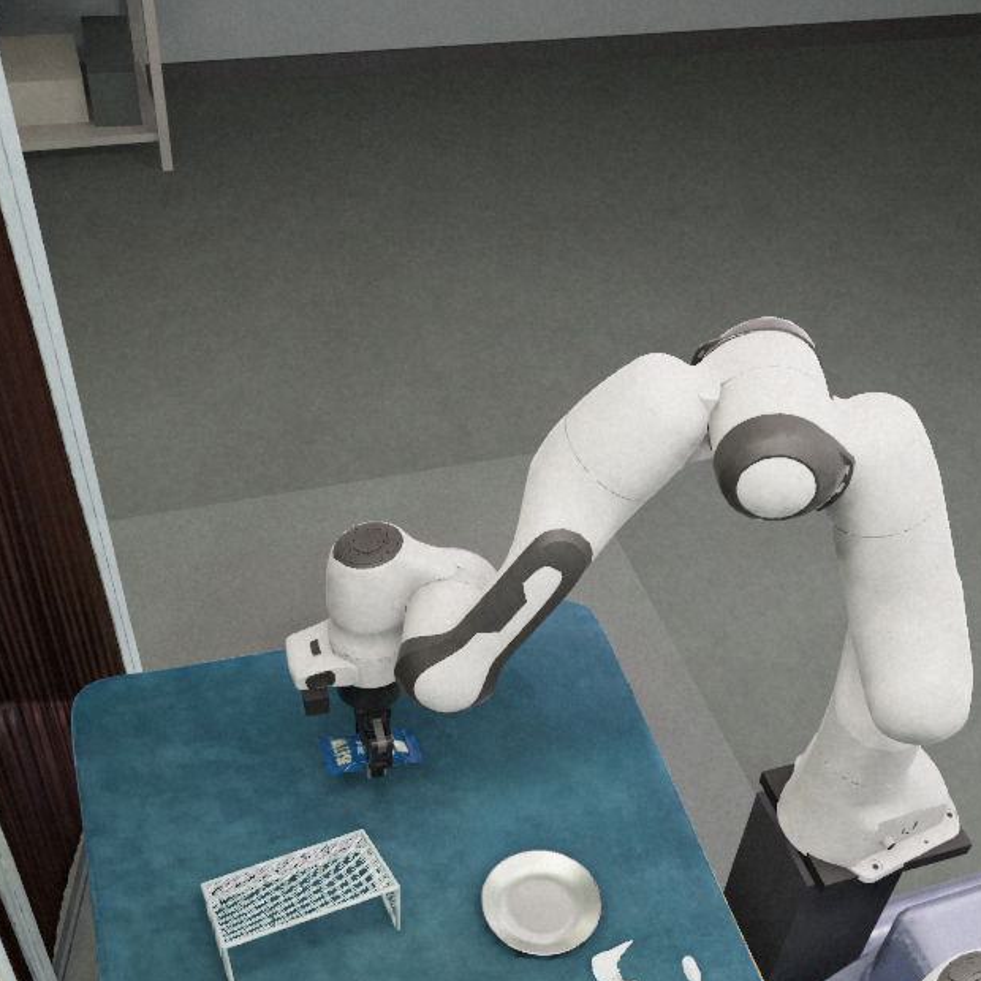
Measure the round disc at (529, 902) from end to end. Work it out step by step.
Actual size ≈ 13.6 cm
Edges: (481, 902), (601, 902)
Apparent size = 601 - 481 = 120 px
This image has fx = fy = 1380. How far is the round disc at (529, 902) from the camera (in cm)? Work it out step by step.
Distance = focal length × actual size / apparent size = 1380 × 13.6 / 120 = 156.4 cm
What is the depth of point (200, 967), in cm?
146.7
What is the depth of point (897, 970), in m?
1.592
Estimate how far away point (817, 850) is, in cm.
161.9
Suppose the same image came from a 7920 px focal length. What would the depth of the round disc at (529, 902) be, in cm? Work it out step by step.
Distance = focal length × actual size / apparent size = 7920 × 13.6 / 120 = 897.6 cm
